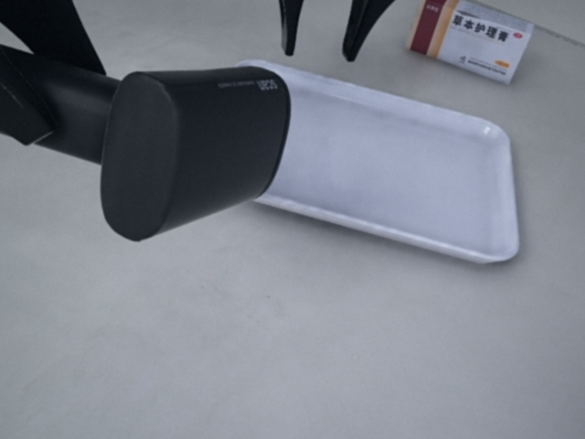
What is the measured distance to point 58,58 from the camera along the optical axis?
0.31 metres

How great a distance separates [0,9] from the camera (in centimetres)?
30.1

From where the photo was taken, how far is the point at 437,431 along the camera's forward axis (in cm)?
35.8

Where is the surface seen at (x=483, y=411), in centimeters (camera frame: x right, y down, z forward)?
(11.3, 11.3, 37.4)

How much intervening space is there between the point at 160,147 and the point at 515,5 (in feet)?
2.52

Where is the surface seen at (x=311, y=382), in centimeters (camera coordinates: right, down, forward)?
(1.1, 9.4, 36.8)

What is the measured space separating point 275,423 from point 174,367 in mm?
66

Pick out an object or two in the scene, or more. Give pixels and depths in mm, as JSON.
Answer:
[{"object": "white tray", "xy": [408, 192], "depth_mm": 509}, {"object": "black barcode scanner", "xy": [226, 153], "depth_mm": 284}]

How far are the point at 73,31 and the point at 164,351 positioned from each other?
180 mm

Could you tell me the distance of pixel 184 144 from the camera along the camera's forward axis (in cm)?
25.5

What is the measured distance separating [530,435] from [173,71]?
0.28 metres

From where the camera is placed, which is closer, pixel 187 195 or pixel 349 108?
pixel 187 195

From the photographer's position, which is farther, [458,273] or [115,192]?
[458,273]

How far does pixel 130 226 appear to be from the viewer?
27.3 cm

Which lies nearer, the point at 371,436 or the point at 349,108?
the point at 371,436

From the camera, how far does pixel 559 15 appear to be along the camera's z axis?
34.60 inches

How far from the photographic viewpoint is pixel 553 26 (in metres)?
0.84

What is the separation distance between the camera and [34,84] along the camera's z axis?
11.13 inches
